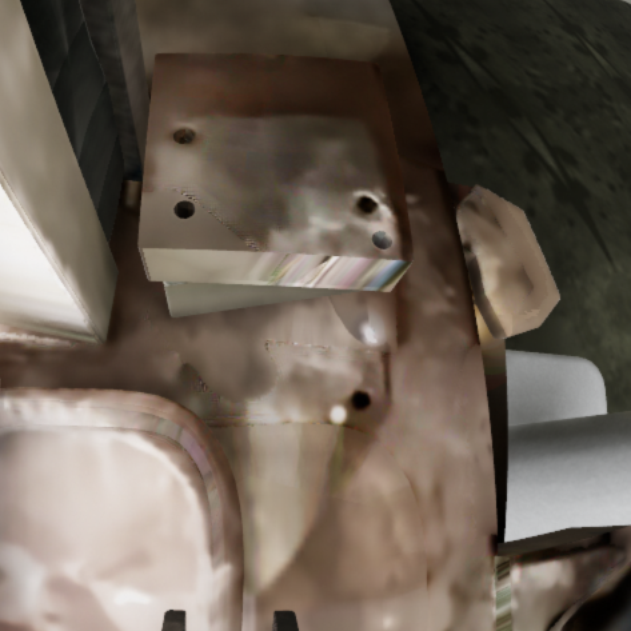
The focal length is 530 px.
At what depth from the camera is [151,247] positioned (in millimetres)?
198

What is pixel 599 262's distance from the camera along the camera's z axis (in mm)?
1360

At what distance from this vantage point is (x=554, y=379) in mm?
871

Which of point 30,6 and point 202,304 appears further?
point 202,304

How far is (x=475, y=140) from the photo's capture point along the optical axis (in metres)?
1.426

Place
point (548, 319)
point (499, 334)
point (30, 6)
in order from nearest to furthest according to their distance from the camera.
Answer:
point (30, 6), point (499, 334), point (548, 319)

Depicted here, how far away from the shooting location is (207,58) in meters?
0.240

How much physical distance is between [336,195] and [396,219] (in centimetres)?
2.7

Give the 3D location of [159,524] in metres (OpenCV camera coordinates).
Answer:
(-0.064, 0.089, 0.205)

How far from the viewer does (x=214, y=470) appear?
195 millimetres

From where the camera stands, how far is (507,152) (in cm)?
143.5

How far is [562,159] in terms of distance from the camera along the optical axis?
58.18 inches

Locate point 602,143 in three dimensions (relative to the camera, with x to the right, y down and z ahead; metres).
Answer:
(0.987, -0.575, 1.557)

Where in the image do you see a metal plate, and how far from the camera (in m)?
[263, 202], 0.213 m

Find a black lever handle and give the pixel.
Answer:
(604,615)

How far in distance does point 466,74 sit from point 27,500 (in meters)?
1.704

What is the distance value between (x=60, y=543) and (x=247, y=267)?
0.145 m

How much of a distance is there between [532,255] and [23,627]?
36.8 centimetres

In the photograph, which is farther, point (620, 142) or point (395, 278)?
point (620, 142)
